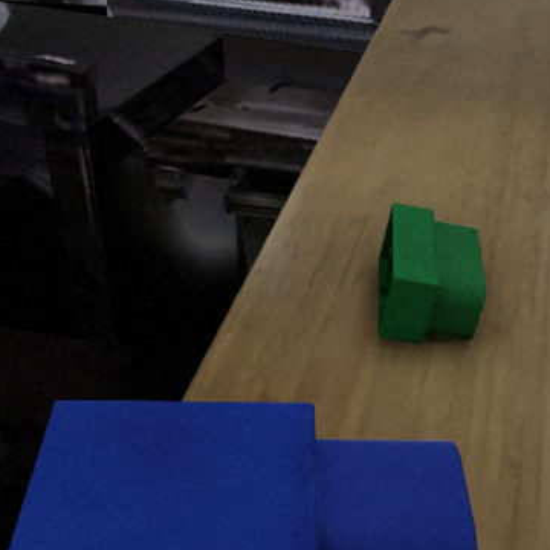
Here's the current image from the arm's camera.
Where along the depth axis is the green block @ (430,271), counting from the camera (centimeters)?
Relative to the camera, the green block @ (430,271) sits at a depth of 37.8 cm.
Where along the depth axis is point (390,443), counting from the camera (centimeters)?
Relative to the camera, point (390,443) sits at a depth of 13.1 cm.
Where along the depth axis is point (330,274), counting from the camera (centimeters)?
Relative to the camera, point (330,274) sits at a depth of 43.7 cm.
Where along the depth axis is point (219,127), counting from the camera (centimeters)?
Relative to the camera, point (219,127) sits at a depth of 119.9 cm.
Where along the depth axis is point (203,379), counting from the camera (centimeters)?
Relative to the camera, point (203,379) sits at a depth of 37.3 cm.
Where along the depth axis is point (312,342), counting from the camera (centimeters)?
Relative to the camera, point (312,342) sits at a depth of 39.2 cm.
